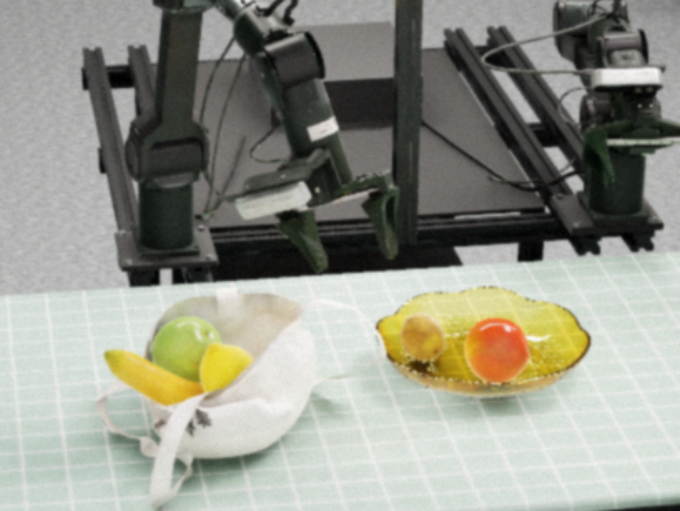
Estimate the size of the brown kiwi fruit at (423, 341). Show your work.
Actual size: about 5.8 cm
Endpoints: (423, 312), (423, 360)
Size in pixels = 360 - 312 = 48 px
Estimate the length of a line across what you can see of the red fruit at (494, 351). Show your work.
Actual size: about 7.2 cm
Endpoints: (468, 364), (525, 336)
Size in pixels = sqrt((525 - 468)^2 + (364 - 336)^2) = 64 px
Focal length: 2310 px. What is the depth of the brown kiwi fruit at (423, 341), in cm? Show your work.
Depth = focal length * actual size / size in pixels = 2310 * 5.8 / 48 = 279.1 cm
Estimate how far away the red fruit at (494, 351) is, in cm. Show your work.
Depth = focal length * actual size / size in pixels = 2310 * 7.2 / 64 = 259.9 cm
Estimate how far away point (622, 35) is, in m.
2.968
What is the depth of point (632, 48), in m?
2.957
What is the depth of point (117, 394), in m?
2.644
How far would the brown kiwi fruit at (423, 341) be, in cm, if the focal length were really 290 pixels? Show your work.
Depth = focal length * actual size / size in pixels = 290 * 5.8 / 48 = 35.0 cm
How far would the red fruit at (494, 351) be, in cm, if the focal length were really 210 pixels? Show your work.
Depth = focal length * actual size / size in pixels = 210 * 7.2 / 64 = 23.6 cm
